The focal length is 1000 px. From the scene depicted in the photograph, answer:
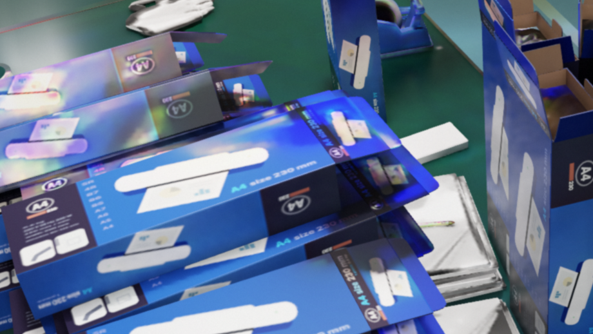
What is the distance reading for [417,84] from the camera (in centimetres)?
182.1

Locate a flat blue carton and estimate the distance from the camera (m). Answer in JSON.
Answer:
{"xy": [243, 206], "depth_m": 1.081}

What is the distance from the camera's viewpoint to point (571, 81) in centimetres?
114.3

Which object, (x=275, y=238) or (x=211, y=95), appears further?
(x=211, y=95)

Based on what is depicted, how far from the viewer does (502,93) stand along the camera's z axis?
1237 millimetres

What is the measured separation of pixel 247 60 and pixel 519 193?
891mm

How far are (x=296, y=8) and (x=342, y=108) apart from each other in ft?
3.169

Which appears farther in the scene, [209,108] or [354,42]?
[354,42]

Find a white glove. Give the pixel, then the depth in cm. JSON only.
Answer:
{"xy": [170, 10], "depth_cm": 215.0}

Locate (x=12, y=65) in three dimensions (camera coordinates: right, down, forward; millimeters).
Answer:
(-600, -215, 2097)

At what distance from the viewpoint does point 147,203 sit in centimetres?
108.6

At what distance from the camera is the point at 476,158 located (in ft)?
5.331

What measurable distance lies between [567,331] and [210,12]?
1200 millimetres

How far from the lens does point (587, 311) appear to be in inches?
47.29

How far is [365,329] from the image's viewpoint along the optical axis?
0.986 m

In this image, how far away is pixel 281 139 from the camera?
1.147 m

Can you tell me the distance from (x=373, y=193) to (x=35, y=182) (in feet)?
1.432

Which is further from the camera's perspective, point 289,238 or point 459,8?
point 459,8

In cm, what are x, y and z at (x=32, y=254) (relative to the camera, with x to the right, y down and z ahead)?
(-27.8, 9.2, 104.3)
